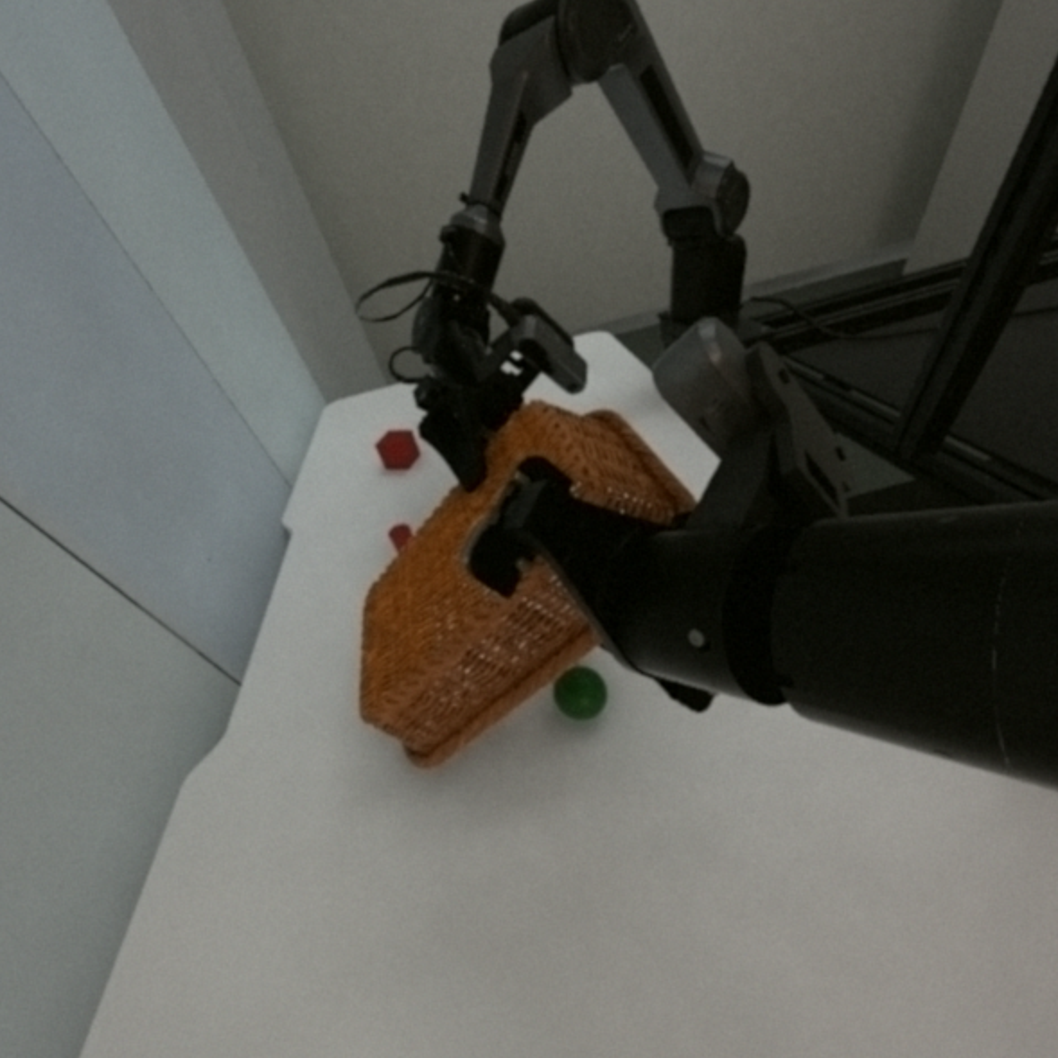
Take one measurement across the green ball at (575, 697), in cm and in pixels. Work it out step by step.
Real size ~ 4.3 cm
Endpoints: (561, 712), (599, 674)
Size in pixels = sqrt((599 - 561)**2 + (712 - 674)**2) = 54 px
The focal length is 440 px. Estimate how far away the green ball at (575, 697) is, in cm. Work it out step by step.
Distance = focal length * real size / size in pixels = 440 * 4.3 / 54 = 35.0 cm
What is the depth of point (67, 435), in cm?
39.1
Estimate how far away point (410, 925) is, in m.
0.292
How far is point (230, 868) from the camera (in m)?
0.340
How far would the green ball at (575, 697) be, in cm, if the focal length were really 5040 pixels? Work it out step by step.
Distance = focal length * real size / size in pixels = 5040 * 4.3 / 54 = 401.3 cm
